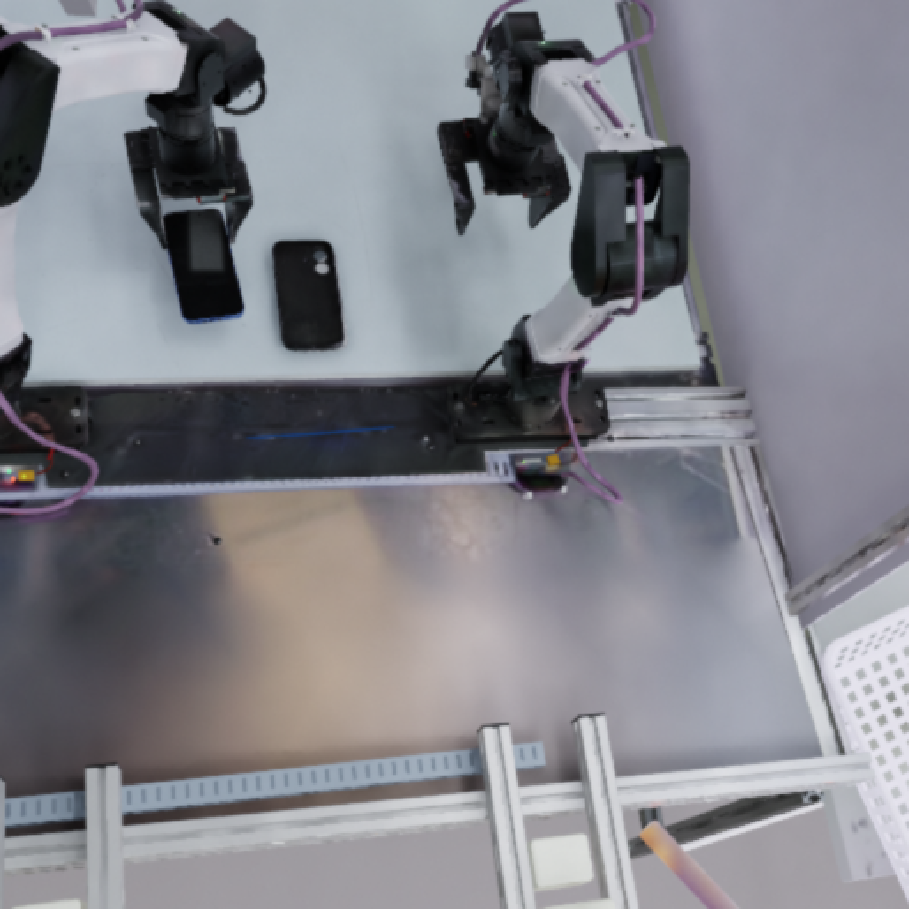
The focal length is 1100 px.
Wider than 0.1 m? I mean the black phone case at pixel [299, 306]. No
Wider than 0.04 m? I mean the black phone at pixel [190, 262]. Yes
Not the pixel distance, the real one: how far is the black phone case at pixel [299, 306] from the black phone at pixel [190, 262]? I'd say 0.14 m.
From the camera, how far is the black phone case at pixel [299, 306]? 1.36 m from the camera.
